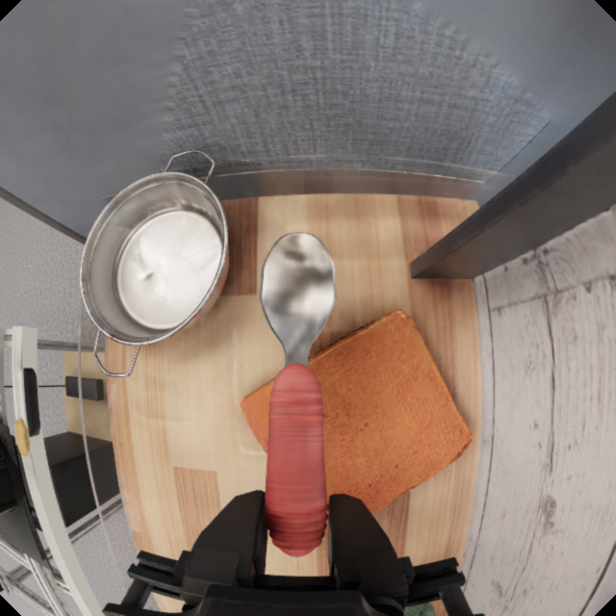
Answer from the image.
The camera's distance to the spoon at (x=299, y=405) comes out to 0.098 metres.
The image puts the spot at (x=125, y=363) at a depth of 0.164 metres.
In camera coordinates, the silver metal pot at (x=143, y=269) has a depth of 0.172 metres.
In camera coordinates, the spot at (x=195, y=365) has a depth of 0.164 metres.
